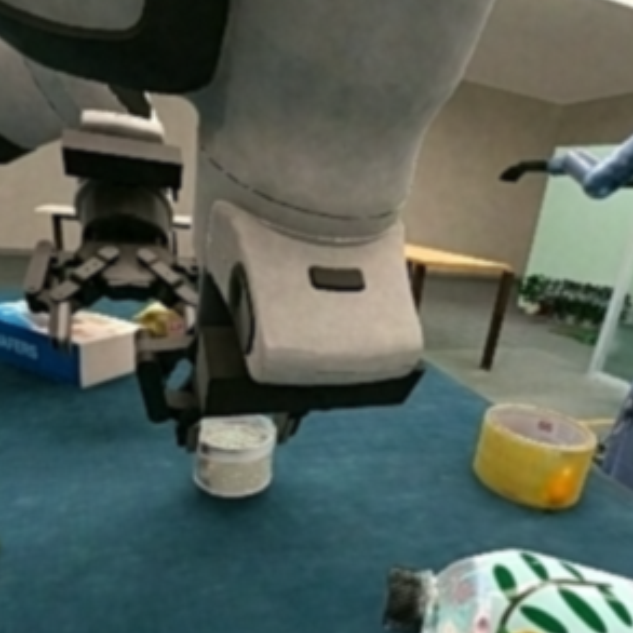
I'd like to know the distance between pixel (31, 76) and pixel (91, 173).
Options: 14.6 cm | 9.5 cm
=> 9.5 cm
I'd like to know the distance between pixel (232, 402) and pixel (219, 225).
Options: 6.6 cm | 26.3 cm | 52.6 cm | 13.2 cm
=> 6.6 cm
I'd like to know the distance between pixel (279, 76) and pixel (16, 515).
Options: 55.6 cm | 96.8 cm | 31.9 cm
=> 31.9 cm
